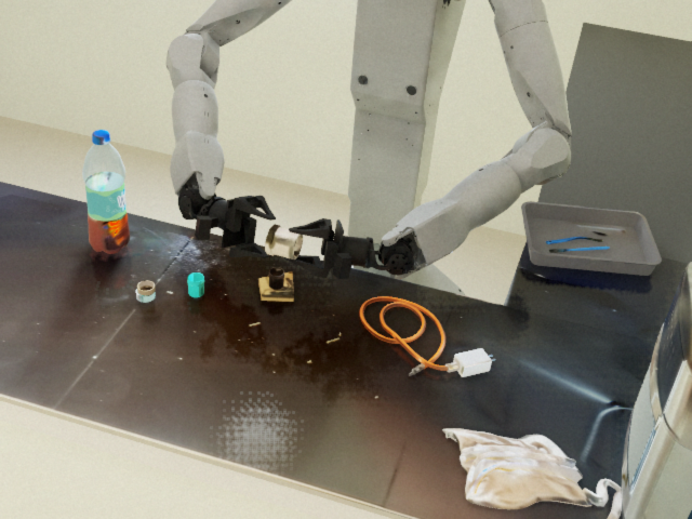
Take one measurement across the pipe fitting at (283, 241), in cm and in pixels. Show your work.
Real size ~ 5.5 cm
Opposite edges: (279, 256), (288, 229)
Size in the image = sqrt((288 - 279)**2 + (256 - 229)**2) = 28 px
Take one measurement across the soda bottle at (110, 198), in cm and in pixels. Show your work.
Real size ~ 7.9 cm
Opposite edges: (86, 200), (125, 197)
Size in the image = sqrt((125 - 86)**2 + (200 - 197)**2) = 39 px
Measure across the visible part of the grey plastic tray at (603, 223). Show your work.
Real size ~ 30.1 cm
Opposite edges: (525, 232), (656, 245)
Size in the image = sqrt((656 - 525)**2 + (245 - 232)**2) = 132 px
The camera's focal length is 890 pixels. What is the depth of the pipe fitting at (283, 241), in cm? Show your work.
Distance from the camera = focal length * real size / size in the image = 890 * 5.5 / 28 = 174.8 cm
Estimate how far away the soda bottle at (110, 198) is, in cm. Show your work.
Distance from the camera = focal length * real size / size in the image = 890 * 7.9 / 39 = 180.3 cm
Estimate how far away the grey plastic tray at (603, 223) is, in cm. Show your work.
Distance from the camera = focal length * real size / size in the image = 890 * 30.1 / 132 = 202.9 cm
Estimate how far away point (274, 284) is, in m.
1.841
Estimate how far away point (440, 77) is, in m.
2.237
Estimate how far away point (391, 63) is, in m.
2.071
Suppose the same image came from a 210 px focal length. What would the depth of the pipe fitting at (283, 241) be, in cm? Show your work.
Distance from the camera = focal length * real size / size in the image = 210 * 5.5 / 28 = 41.2 cm
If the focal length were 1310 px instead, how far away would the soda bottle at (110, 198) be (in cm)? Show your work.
Distance from the camera = focal length * real size / size in the image = 1310 * 7.9 / 39 = 265.4 cm
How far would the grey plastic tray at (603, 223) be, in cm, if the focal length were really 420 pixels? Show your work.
Distance from the camera = focal length * real size / size in the image = 420 * 30.1 / 132 = 95.8 cm
